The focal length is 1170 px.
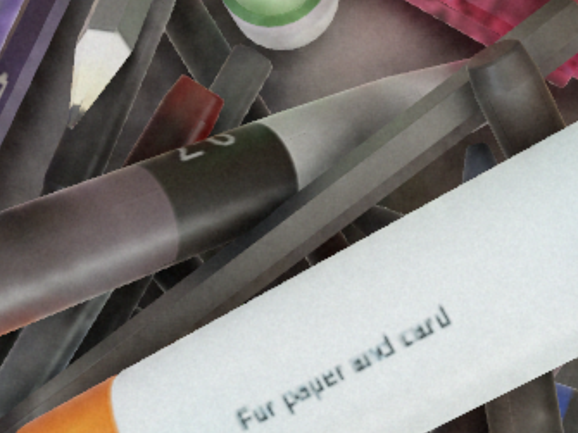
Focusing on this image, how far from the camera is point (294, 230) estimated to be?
0.500ft

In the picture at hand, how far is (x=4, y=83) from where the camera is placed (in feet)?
0.59

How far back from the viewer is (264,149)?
0.505ft

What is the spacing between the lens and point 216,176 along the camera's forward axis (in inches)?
5.86

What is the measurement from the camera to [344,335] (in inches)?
5.16

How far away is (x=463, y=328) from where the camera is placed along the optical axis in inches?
5.08
